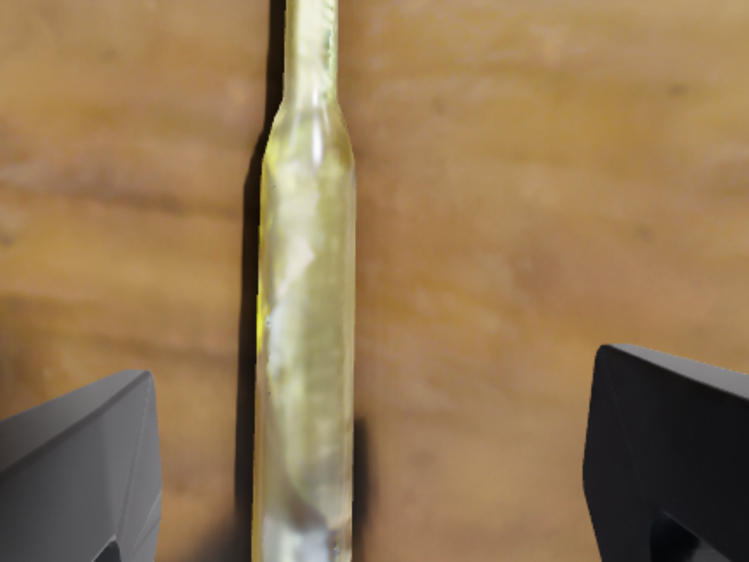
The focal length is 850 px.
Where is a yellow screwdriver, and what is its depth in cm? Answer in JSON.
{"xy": [314, 554], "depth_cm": 10.7}
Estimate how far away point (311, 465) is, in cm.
10.6
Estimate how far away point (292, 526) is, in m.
0.11
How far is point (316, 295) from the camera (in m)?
0.10
